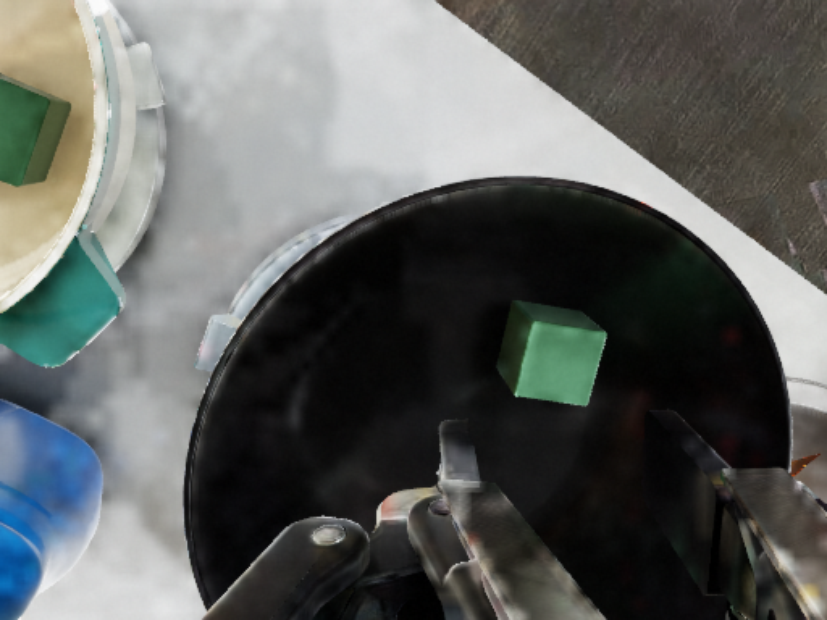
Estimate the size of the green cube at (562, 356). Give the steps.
Actual size ≈ 3.3 cm
Edges: (502, 342), (598, 365)
Size in the image = sqrt((598 - 502)^2 + (365 - 342)^2) = 99 px
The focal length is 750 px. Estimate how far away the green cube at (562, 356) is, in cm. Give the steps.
Distance from the camera = focal length * actual size / size in the image = 750 * 3.3 / 99 = 25.0 cm
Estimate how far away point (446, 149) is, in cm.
27.4
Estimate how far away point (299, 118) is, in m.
0.263
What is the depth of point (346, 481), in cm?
25.9
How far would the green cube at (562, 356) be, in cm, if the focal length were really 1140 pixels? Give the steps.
Distance from the camera = focal length * actual size / size in the image = 1140 * 3.3 / 99 = 38.0 cm
